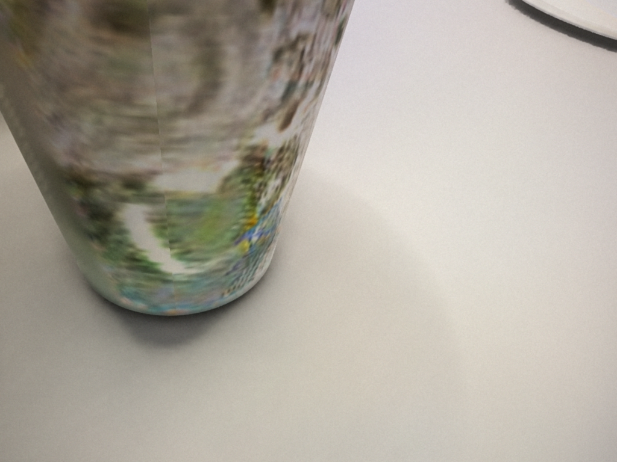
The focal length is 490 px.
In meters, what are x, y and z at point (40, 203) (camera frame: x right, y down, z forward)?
(-0.088, -0.009, 0.160)

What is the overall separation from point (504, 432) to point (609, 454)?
2.7 centimetres

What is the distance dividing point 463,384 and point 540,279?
0.056m

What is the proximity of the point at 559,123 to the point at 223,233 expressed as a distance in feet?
0.686

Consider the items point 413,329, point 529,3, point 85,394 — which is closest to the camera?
point 85,394

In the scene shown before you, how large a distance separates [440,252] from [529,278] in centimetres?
3.1

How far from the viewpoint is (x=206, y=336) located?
0.435 ft

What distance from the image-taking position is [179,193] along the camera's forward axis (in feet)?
0.320

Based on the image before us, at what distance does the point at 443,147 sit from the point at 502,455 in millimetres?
135

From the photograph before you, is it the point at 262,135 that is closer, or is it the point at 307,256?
the point at 262,135

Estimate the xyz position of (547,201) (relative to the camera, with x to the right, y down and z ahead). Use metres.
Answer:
(0.097, -0.012, 0.199)

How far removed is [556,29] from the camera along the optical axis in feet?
1.166

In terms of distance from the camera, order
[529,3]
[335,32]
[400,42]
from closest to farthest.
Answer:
[335,32] < [400,42] < [529,3]

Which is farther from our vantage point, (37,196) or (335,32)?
(37,196)

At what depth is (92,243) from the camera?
113 mm

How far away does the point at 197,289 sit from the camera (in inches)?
4.97

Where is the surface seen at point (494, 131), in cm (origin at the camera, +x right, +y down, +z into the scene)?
(8.9, -4.8, 23.5)

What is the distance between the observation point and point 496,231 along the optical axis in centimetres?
18.1

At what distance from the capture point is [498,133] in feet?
0.767

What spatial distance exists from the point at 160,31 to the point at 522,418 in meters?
0.124

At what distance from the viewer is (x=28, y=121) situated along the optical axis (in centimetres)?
8.9

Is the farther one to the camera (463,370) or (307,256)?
(307,256)

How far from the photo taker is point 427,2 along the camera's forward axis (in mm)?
360
